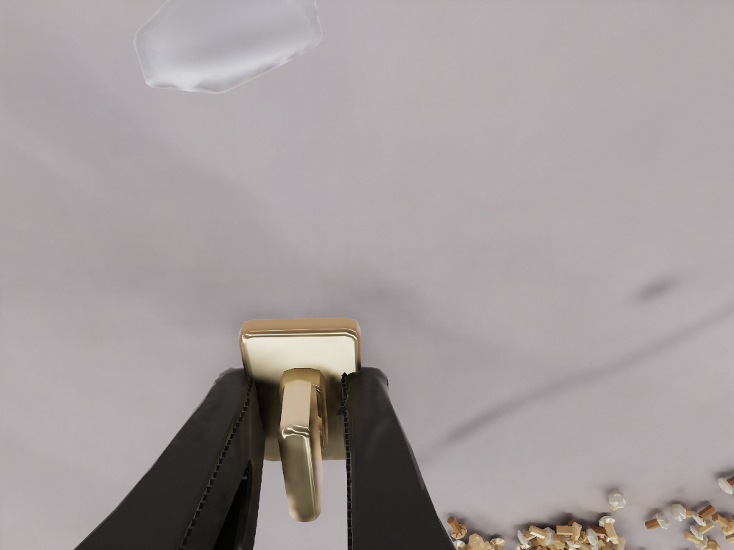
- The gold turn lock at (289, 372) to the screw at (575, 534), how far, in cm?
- Approx. 10.6 centimetres
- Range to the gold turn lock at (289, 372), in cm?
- Approx. 8.8 centimetres
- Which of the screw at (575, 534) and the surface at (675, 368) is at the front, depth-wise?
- The surface at (675, 368)
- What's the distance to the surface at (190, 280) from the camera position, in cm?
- Approx. 10.8 centimetres
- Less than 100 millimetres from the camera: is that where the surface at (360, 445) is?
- Yes
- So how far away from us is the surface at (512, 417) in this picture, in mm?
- Approx. 135 millimetres
